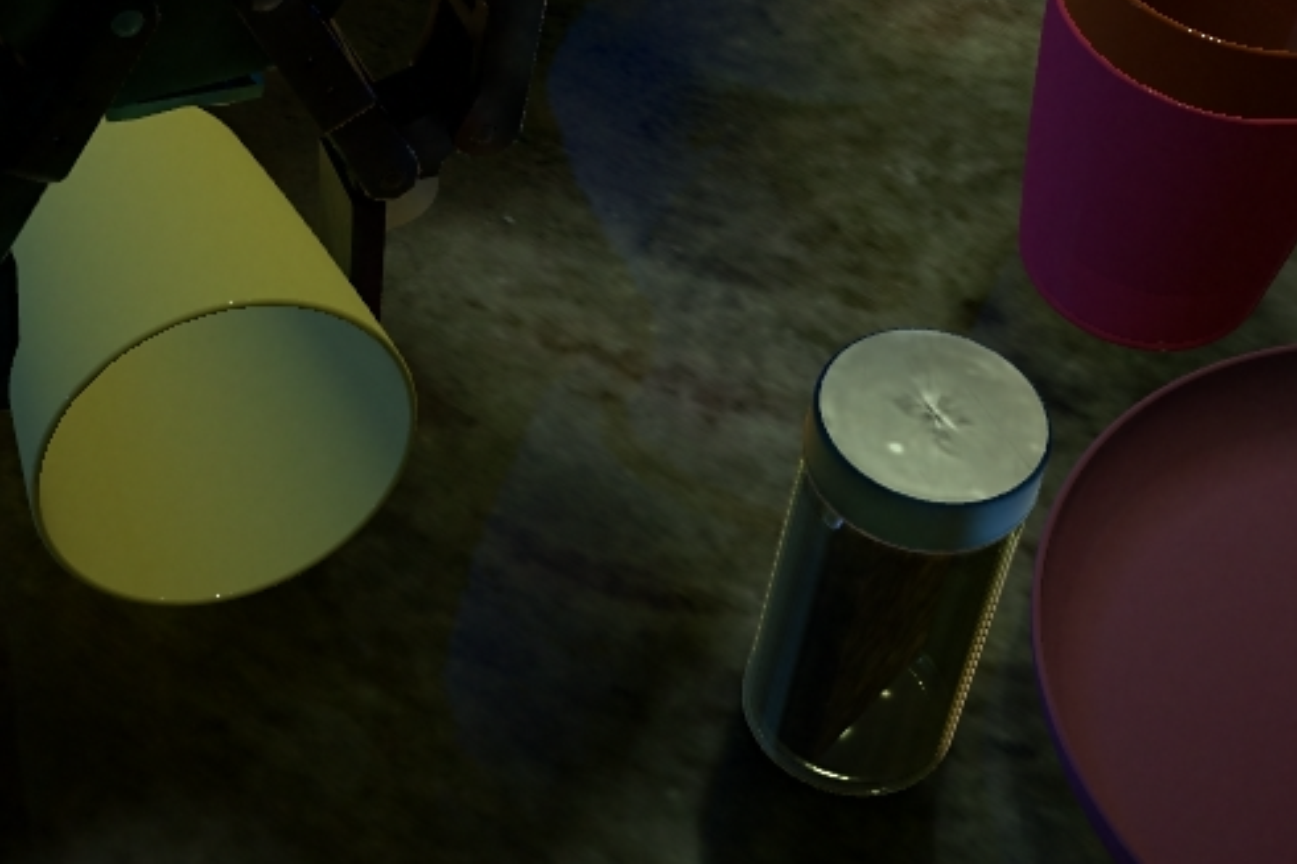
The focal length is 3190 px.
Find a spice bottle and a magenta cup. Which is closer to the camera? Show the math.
Spice bottle: pixel (841, 696), depth: about 60.9 cm
Magenta cup: pixel (1219, 212), depth: about 68.0 cm
Comparison: 60.9 < 68.0
Closer: spice bottle
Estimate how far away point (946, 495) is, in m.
0.568
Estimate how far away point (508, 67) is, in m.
0.603
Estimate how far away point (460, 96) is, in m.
0.612
